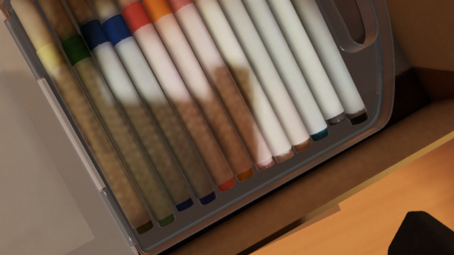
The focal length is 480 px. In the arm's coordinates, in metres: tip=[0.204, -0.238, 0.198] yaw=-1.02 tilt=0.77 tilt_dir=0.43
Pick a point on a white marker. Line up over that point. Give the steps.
White marker: pixel (127, 5)
Where the gripper would land: (139, 195)
Error right in the picture ≈ -0.006 m
Error up in the picture ≈ 0.090 m
Picture right, in the arm's axes = (cos(yaw), sin(yaw)) = (cos(-1.02), sin(-1.02)) = (0.523, -0.852)
Picture up, in the arm's axes = (-sin(yaw), cos(yaw)) = (0.852, 0.523)
Move = error right × picture right + error up × picture up = -0.006 × (0.523, -0.852) + 0.090 × (0.852, 0.523) = (0.074, 0.052) m
Goal = tip + move = (0.204, -0.238) + (0.074, 0.052) = (0.278, -0.186) m
Distance to move = √(0.074² + 0.052²) = 0.090 m
Lined up before the move (within 0.02 m)? 0.090 ≥ 0.02, so no
